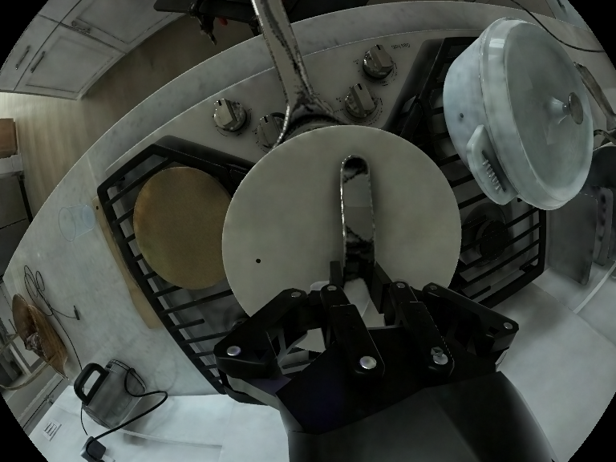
Seen from the wrist camera, the round tan disc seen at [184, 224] is offset from the fingertips by 8 inches to the left.
In the wrist camera frame, the gripper points at the black stove grate seen at [489, 303] by going down.
You point straight at the white pot seen at [488, 174] after moving 6 inches to the right and 3 inches up.
For the fingertips to be even with the black stove grate seen at [489, 303], the arm must advance 6 inches.
The depth at the round tan disc is 12 inches.
